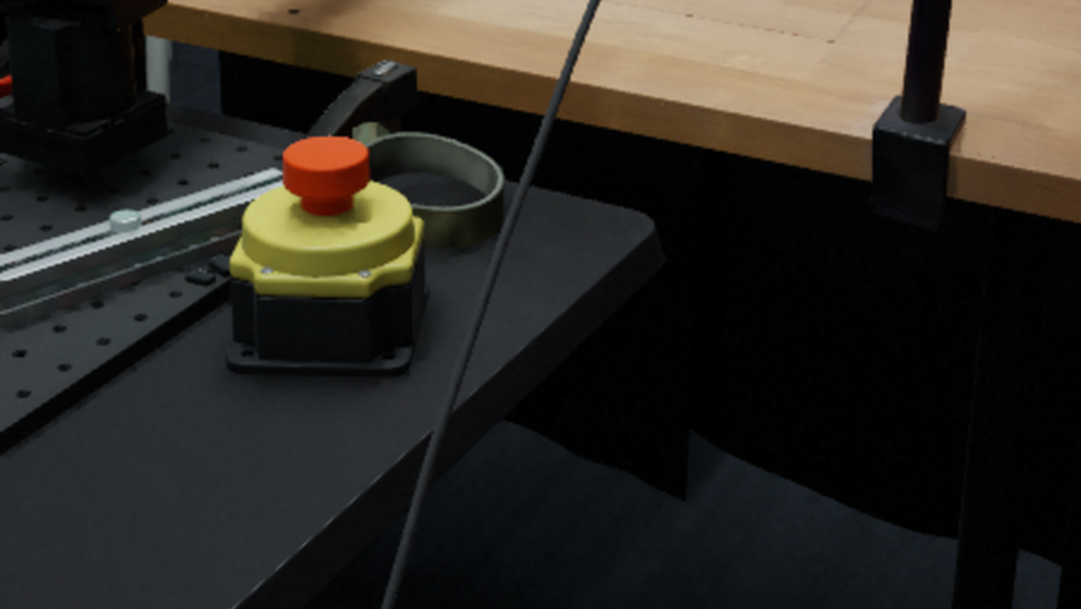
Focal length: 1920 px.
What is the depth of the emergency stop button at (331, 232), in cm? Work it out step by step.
Real size ≈ 10.9 cm
Endpoints: (324, 376), (336, 137)
Size in the image = √((336 − 324)² + (376 − 137)²) = 239 px
Depth = focal length × real size ÷ size in the image = 1920 × 10.9 ÷ 239 = 87.6 cm
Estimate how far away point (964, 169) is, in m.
1.12
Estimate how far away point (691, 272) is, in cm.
216.1
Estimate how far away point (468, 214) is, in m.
1.00
